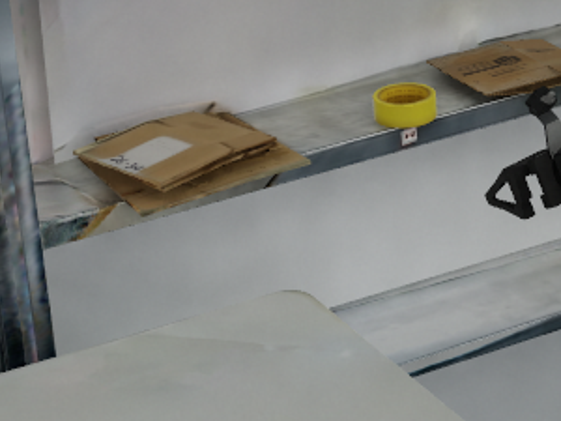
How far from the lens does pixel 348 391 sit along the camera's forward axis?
2762 mm

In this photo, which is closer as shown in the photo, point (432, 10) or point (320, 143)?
point (320, 143)

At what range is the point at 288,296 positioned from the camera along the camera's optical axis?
9.928ft

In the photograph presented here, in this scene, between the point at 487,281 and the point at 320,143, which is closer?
the point at 320,143

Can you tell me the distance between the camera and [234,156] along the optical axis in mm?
3062

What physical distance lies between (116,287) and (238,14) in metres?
0.48

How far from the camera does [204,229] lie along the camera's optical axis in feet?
11.03

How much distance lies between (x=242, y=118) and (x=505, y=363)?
0.77 metres

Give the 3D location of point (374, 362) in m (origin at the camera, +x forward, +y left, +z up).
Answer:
(2.830, -0.126, -0.203)

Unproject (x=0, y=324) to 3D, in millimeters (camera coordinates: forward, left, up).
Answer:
(3011, 400, -163)

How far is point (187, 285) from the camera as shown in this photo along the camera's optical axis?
3394mm

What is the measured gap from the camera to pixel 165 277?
3.37m

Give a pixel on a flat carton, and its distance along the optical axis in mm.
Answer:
[193, 139], 3105 mm

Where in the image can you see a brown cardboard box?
(492,72)

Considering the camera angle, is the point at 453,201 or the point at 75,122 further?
the point at 453,201

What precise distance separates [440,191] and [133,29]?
0.68m

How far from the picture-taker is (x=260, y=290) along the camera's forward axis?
3.47 m

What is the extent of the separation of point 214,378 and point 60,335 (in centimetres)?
56.2

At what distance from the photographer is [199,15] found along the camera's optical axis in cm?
318.9
